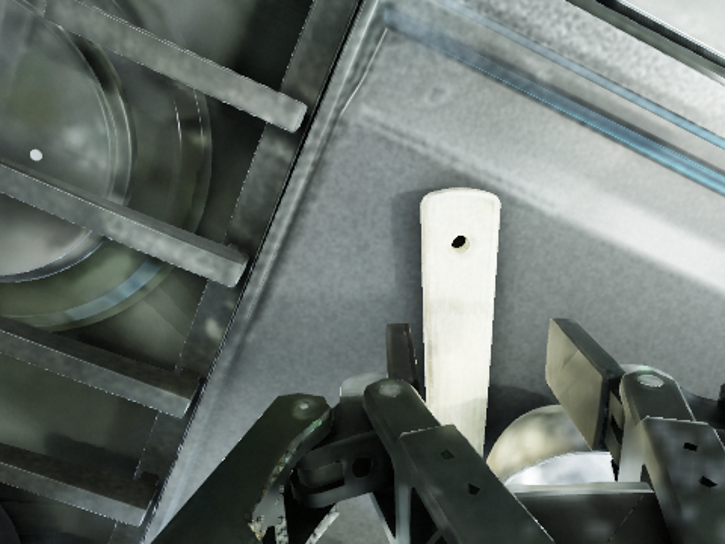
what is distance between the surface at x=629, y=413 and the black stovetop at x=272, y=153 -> The surface at x=629, y=413 and the black stovetop at x=272, y=153 sit about 148 mm from each other.
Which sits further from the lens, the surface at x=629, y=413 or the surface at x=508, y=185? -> As for the surface at x=508, y=185 and the surface at x=629, y=413, the farther away is the surface at x=508, y=185.
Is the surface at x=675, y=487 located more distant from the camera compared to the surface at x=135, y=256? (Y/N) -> N
